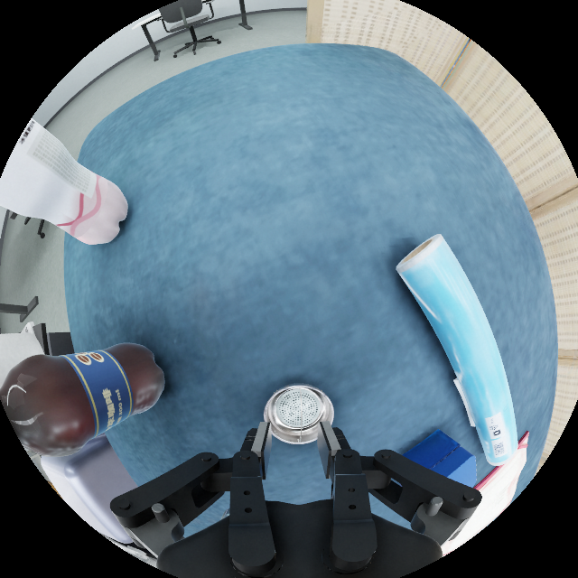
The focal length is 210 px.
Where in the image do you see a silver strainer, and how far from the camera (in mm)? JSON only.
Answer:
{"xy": [287, 414], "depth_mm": 149}

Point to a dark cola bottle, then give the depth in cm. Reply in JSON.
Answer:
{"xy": [126, 372], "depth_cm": 10.7}

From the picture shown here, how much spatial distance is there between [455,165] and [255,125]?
0.248 metres

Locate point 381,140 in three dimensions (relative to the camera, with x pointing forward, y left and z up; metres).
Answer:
(0.180, -0.102, 0.164)

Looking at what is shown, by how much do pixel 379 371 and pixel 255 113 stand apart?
294 mm

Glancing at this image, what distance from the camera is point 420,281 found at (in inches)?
5.05

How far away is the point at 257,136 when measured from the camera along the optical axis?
18.0 cm

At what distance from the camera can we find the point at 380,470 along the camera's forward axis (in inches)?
2.62

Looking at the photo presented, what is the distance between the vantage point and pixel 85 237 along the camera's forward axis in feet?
0.422

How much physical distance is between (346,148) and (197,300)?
0.201 metres

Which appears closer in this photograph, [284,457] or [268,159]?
[284,457]

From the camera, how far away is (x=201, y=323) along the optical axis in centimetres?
15.9

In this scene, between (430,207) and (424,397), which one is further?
(430,207)

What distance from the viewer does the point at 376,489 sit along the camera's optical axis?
2.54 inches

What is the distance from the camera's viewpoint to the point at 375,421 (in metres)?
0.149

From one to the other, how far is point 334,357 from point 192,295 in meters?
0.123

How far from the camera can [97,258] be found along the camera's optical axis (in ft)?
0.547

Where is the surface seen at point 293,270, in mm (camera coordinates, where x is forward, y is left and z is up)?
(164, -4, 14)

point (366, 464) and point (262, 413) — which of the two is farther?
point (262, 413)

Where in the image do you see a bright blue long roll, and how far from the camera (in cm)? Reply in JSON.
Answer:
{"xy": [468, 317], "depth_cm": 11.3}
